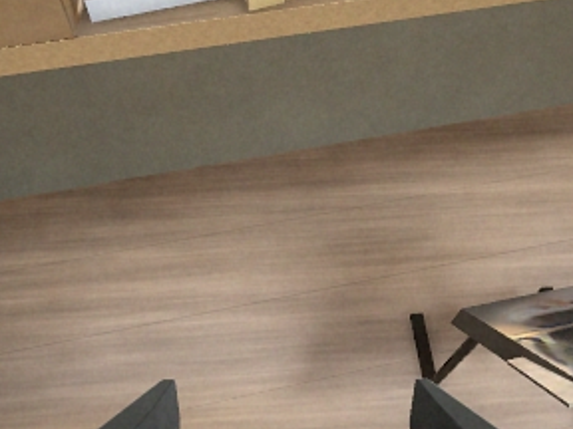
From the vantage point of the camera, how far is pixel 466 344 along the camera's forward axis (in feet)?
2.456

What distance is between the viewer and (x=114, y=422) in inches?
3.38

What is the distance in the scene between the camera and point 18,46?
0.308 m

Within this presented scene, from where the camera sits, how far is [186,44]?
1.089 ft

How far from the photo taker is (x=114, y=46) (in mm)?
322

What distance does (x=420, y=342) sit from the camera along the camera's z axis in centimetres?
98.7

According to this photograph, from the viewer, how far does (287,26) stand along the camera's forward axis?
0.338 metres

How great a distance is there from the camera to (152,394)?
3.94 inches

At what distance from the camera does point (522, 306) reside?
25.38 inches
